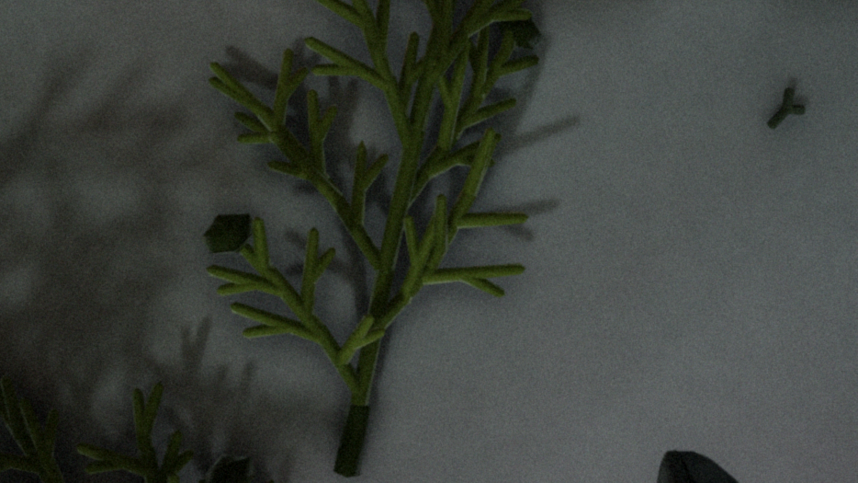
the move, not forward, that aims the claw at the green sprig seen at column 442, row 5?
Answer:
15 mm right, 17 mm up
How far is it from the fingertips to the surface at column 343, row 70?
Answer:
about 78 mm
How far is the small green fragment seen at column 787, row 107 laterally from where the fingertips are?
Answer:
71 mm right
